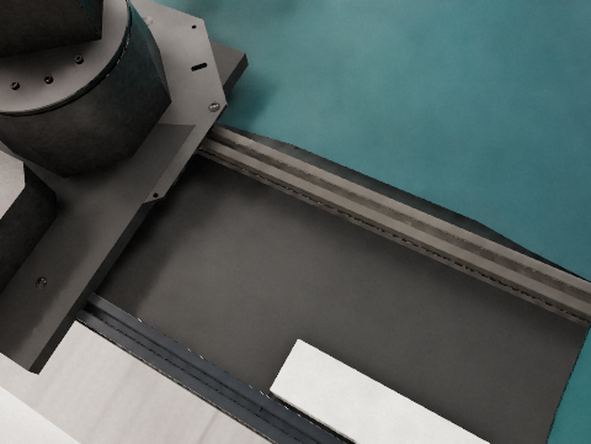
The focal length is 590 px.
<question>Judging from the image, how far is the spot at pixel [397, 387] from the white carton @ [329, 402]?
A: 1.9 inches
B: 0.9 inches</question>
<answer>A</answer>
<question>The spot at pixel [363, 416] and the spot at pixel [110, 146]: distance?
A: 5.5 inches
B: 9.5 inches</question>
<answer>B</answer>
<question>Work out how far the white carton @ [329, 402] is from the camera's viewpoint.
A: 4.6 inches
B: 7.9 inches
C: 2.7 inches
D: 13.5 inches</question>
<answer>D</answer>
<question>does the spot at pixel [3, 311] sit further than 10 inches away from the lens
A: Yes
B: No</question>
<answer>A</answer>
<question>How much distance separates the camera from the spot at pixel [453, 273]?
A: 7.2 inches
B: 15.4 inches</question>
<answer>B</answer>
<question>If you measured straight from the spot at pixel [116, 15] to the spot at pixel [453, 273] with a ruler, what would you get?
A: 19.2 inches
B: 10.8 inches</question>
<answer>B</answer>
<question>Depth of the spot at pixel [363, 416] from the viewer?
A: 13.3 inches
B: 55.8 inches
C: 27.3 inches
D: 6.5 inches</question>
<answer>A</answer>
